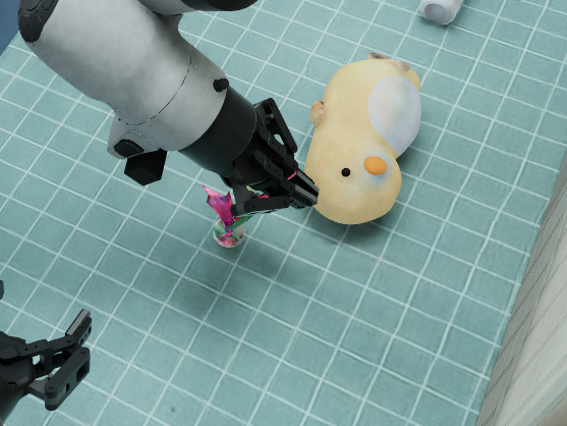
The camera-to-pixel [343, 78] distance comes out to 102.8 cm.
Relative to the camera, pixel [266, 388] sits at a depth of 93.4 cm.
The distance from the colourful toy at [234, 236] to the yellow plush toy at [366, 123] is 19.0 cm.
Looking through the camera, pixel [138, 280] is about 99.2 cm away.
